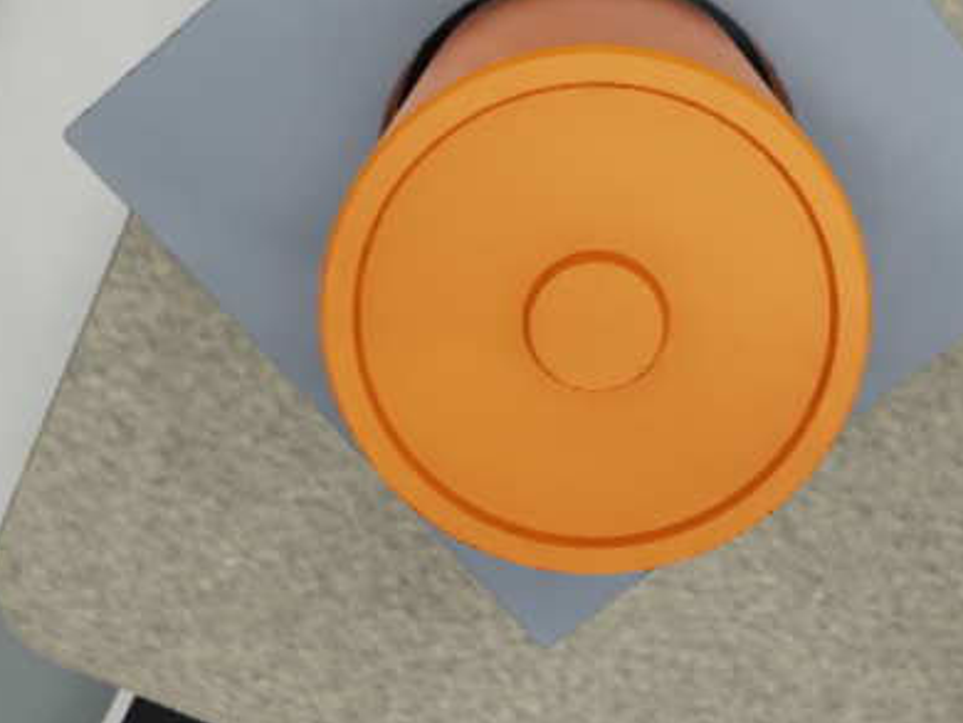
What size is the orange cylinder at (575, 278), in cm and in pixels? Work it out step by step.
Physical size: about 4.9 cm
Endpoints: (402, 105), (792, 494)
Size in the image = sqrt((792 - 402)^2 + (494 - 105)^2) = 551 px
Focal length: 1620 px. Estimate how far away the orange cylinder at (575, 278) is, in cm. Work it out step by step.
Depth = focal length * physical size / size in the image = 1620 * 4.9 / 551 = 14.4 cm
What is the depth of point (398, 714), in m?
0.31
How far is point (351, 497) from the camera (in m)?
0.30
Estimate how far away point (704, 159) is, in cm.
13.8
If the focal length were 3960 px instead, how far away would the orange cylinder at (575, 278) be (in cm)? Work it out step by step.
Depth = focal length * physical size / size in the image = 3960 * 4.9 / 551 = 35.2 cm
